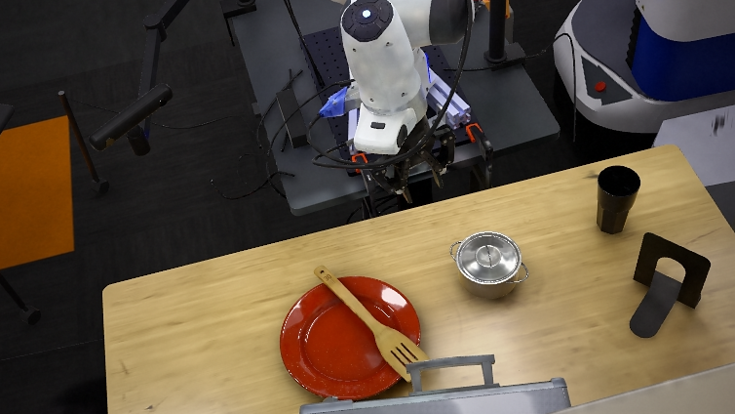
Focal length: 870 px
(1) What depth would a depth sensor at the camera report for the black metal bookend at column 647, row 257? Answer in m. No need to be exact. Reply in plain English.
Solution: Estimated at 1.5 metres.
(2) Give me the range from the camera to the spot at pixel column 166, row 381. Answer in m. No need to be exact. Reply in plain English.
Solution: 1.6 metres from the camera.
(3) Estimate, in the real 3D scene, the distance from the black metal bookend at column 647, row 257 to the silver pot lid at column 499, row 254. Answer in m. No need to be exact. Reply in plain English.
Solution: I get 0.3 metres.
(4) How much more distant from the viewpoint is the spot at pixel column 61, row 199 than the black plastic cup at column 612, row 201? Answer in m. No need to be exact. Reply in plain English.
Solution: Roughly 1.2 metres.
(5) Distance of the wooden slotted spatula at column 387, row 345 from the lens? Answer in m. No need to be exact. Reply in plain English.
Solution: 1.5 metres or so.
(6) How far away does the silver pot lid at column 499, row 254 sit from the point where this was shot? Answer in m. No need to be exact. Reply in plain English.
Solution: The camera is 1.6 metres from the silver pot lid at column 499, row 254.
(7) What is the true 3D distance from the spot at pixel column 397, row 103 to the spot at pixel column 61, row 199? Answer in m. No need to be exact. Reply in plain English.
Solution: I'd say 1.9 metres.
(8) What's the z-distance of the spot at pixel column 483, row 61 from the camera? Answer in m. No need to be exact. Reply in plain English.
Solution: About 2.0 metres from the camera.
